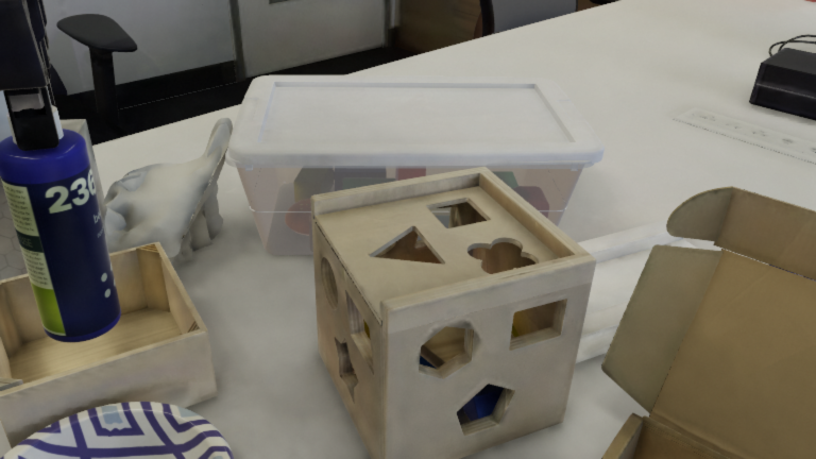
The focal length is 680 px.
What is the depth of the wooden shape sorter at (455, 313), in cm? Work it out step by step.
Physical size ≈ 19.6 cm
Opposite edges: (316, 320), (587, 307)
Apparent size = √((587 − 316)² + (320 − 307)²) = 271 px
Depth = focal length × physical size / apparent size = 680 × 19.6 / 271 = 49.2 cm
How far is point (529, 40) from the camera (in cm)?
133.6
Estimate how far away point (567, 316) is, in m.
0.43
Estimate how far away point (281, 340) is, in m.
0.56
